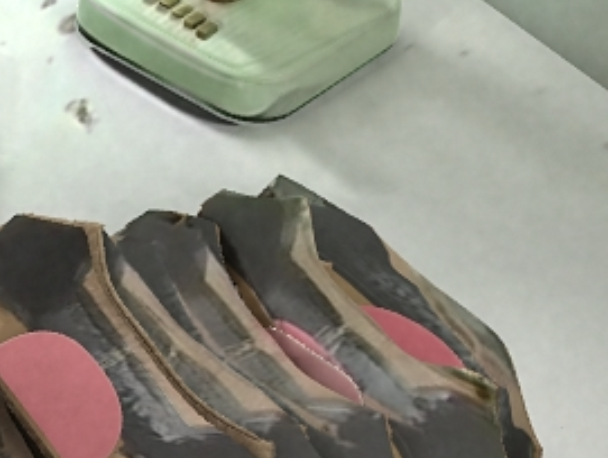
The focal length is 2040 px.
Input: Tell me the distance between the camera and the point at [521, 68].
Output: 6.8 feet
Input: How far away does the point at [30, 216] sit from the point where this was shot?
Output: 5.2 feet
Input: What is the depth value of the point at [606, 358]?
Output: 5.7 feet
Input: Next, the distance between the point at [606, 358] and the point at [521, 68].
Output: 1.4 feet
Input: How far is the point at [351, 86] from me, looking through this camera?
Output: 6.5 feet
Input: Range to the point at [582, 135]?
Output: 6.5 feet
Input: Are the camera and the point at [216, 180] separated by more than 7.7 feet? Write 1 for yes and 0 for no.
Output: 0
